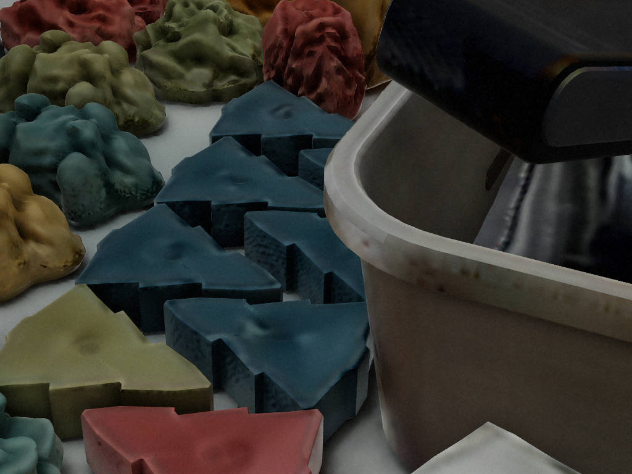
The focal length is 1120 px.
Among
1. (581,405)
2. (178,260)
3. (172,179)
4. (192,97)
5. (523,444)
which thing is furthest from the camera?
(192,97)

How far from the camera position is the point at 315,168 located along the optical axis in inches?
12.47

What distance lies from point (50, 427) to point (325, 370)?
58 millimetres

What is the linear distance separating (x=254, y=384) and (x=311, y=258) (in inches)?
1.81

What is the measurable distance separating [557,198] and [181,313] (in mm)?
99

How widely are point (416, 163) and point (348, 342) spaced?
43 mm

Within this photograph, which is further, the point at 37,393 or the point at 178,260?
the point at 178,260

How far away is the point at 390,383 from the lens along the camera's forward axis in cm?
22.1

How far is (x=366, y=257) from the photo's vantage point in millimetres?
192

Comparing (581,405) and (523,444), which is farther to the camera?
(581,405)

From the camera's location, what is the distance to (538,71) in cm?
17.8

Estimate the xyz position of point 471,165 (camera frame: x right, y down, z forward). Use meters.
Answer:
(0.039, -0.018, 0.280)

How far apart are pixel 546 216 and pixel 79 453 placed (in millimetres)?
126

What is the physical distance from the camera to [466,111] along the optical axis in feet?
0.619

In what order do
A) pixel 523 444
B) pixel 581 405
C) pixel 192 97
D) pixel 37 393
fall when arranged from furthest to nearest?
1. pixel 192 97
2. pixel 37 393
3. pixel 581 405
4. pixel 523 444

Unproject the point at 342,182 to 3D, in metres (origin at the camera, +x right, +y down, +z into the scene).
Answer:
(0.005, -0.010, 0.200)

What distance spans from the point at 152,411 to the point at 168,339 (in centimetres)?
3.6

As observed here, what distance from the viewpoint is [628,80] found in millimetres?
188

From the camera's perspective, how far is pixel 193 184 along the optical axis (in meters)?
0.305

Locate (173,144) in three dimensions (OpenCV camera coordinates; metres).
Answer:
(-0.045, -0.029, 0.353)

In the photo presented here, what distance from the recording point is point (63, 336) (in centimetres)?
25.0

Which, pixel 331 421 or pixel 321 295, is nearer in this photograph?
pixel 331 421

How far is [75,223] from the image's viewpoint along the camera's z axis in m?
0.310
